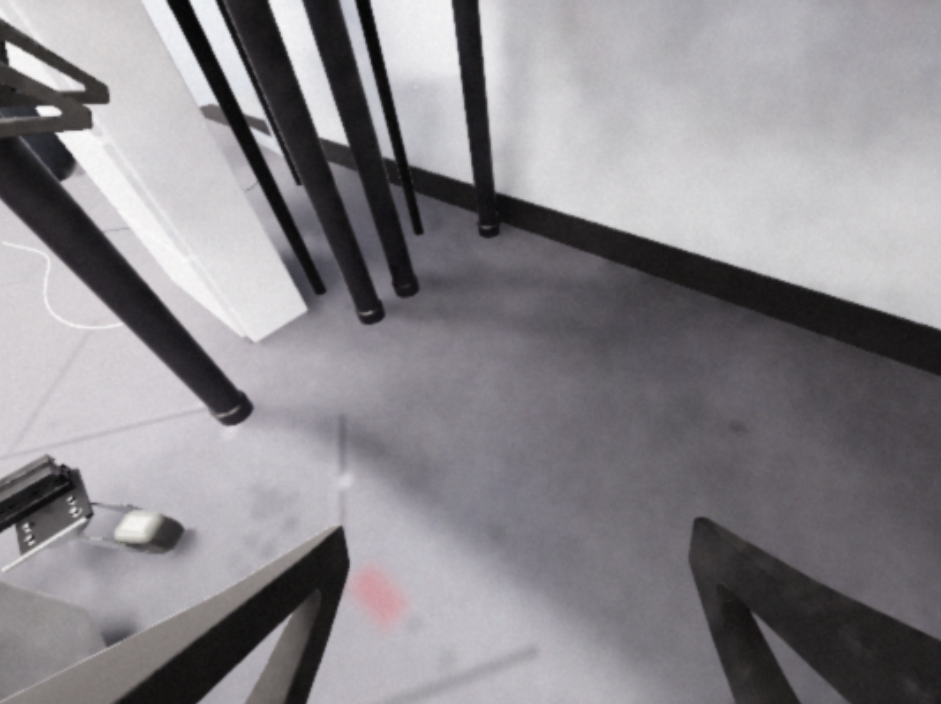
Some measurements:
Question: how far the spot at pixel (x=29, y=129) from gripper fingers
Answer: 438 millimeters

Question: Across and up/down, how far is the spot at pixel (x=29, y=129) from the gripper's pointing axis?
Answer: left by 345 millimeters and up by 137 millimeters

